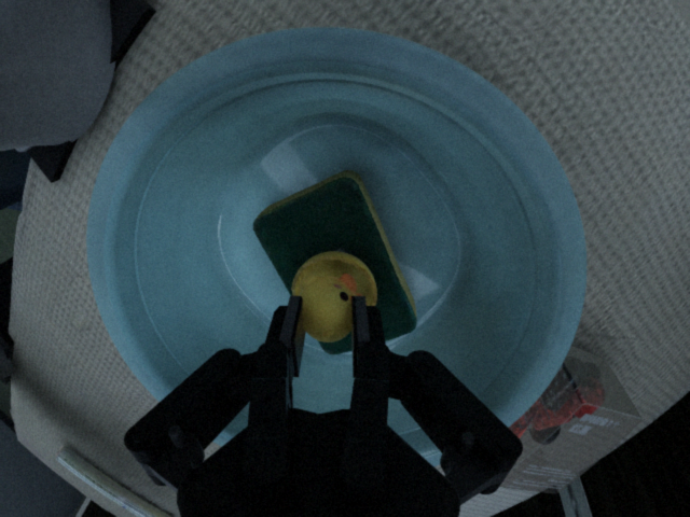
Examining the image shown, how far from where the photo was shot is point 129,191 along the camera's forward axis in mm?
147

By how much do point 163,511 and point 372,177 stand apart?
0.745 metres

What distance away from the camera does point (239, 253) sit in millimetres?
250

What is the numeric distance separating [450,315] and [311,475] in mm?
179

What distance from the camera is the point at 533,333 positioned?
167mm

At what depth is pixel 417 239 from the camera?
23.1 centimetres

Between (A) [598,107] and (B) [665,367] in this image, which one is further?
(B) [665,367]

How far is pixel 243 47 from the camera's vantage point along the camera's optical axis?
0.111m

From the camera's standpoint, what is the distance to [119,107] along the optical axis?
213mm

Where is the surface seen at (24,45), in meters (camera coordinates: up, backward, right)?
(0.122, -0.119, -0.183)

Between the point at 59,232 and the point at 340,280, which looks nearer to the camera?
the point at 340,280

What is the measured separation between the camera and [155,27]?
0.187m

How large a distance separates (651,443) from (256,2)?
2.827ft

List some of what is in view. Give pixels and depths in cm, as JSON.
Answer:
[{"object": "yellow toy duck", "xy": [328, 326], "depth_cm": 16.4}]

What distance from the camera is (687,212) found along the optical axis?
199 mm

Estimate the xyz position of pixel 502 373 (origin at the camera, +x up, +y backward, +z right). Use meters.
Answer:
(-0.067, -0.187, 0.092)

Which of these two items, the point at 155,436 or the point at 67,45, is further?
the point at 67,45

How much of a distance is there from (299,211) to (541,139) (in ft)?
0.425
